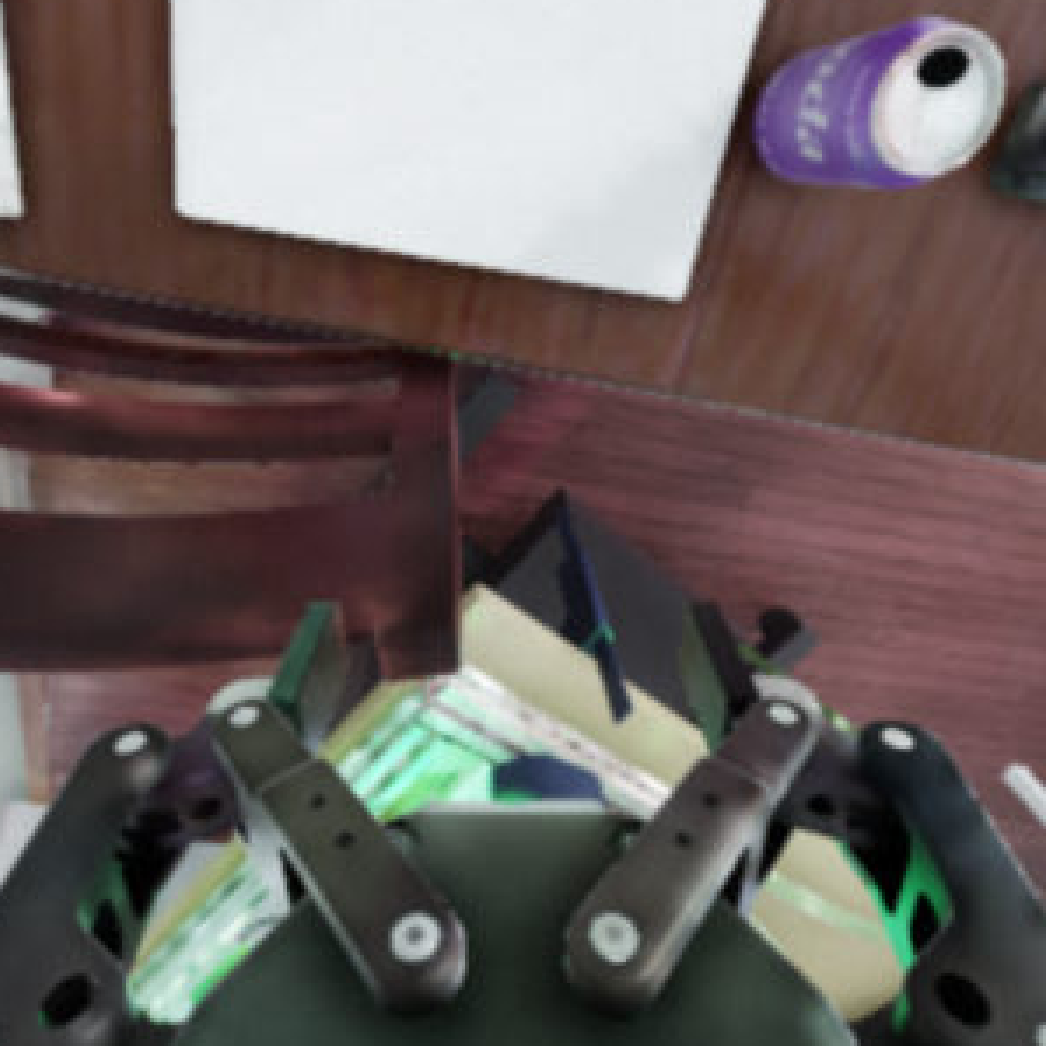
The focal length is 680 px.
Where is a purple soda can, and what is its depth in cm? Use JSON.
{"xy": [900, 117], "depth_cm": 28.5}
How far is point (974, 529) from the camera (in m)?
1.471
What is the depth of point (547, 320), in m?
0.428
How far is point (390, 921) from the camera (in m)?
0.086
